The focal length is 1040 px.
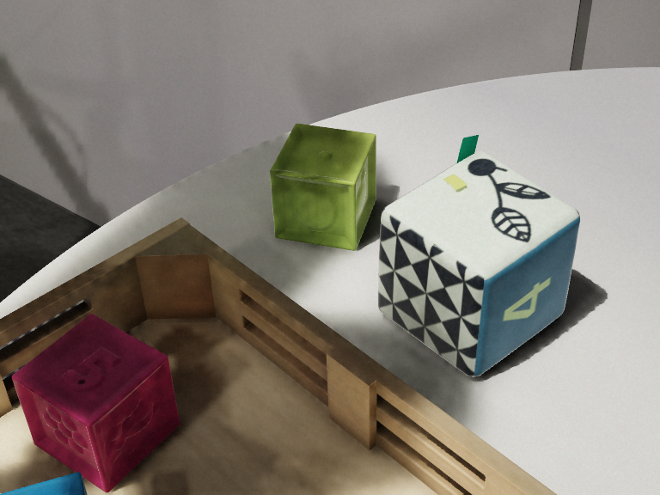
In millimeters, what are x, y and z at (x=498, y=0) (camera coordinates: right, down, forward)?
(172, -253, 1059)

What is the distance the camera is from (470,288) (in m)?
0.520

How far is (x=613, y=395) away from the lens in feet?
1.812

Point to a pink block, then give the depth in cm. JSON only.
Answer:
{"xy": [117, 408], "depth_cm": 49.1}

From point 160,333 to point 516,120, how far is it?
316mm

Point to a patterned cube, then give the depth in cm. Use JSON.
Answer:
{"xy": [462, 273], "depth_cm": 52.0}

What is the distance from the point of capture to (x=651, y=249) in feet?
2.100

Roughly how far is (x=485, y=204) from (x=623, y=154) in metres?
0.209

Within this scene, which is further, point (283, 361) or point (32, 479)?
point (283, 361)

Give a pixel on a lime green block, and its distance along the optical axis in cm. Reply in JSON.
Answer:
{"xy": [336, 193], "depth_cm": 62.5}

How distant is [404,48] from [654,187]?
534 millimetres

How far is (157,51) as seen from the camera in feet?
4.743

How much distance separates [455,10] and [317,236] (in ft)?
1.738

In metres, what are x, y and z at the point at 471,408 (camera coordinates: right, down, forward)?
(0.075, 0.085, 0.548)

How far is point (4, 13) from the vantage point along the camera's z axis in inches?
64.07

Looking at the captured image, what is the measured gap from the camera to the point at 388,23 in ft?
3.819

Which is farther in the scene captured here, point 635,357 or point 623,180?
point 623,180

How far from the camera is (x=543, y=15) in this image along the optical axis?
40.79 inches

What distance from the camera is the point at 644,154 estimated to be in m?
0.715

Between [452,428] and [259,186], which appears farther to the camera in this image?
[259,186]
